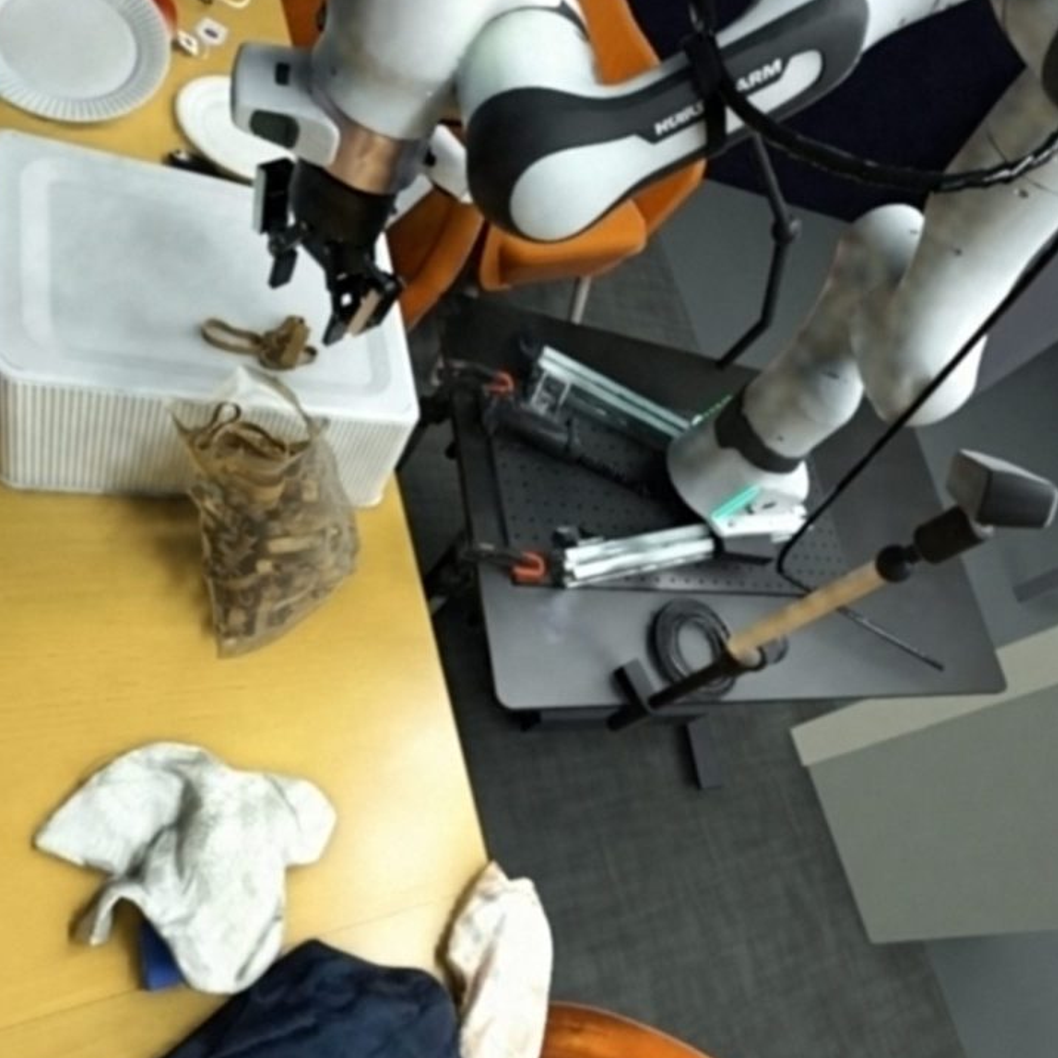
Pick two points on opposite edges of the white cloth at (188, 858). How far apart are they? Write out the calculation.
Actual size: about 19.9 cm
Opposite edges: (64, 803), (285, 901)
Size in the image = sqrt((285 - 64)^2 + (901 - 803)^2) = 242 px
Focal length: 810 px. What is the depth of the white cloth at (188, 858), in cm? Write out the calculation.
Distance from the camera = focal length * actual size / size in the image = 810 * 19.9 / 242 = 66.6 cm
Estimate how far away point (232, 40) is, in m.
1.115
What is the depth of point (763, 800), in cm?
206.2
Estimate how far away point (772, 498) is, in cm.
107.9
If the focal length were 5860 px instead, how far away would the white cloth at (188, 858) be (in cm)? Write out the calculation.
Distance from the camera = focal length * actual size / size in the image = 5860 * 19.9 / 242 = 481.9 cm
